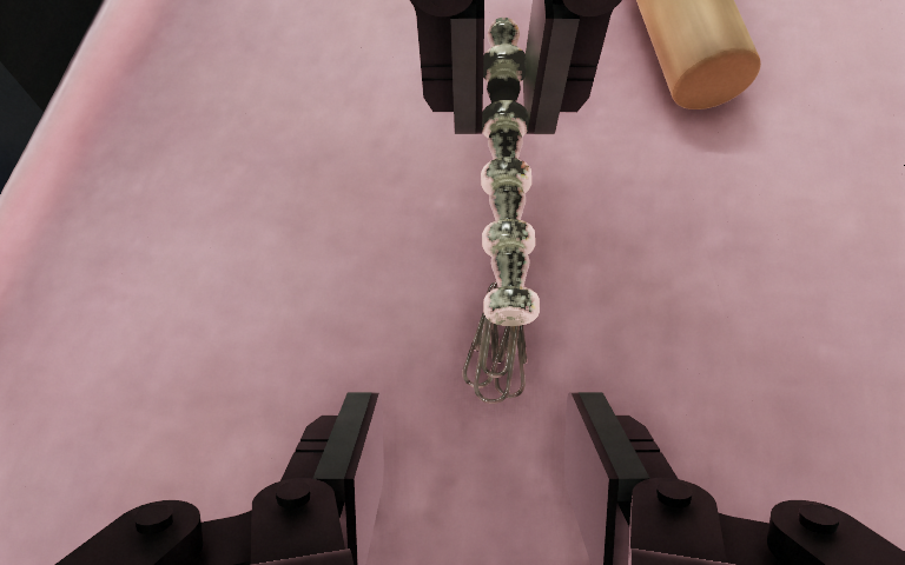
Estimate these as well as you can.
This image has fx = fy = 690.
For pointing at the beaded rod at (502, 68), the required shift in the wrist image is up.
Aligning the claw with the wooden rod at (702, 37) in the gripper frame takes 7 centimetres right and 9 centimetres up.
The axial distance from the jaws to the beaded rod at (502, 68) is 5 centimetres.
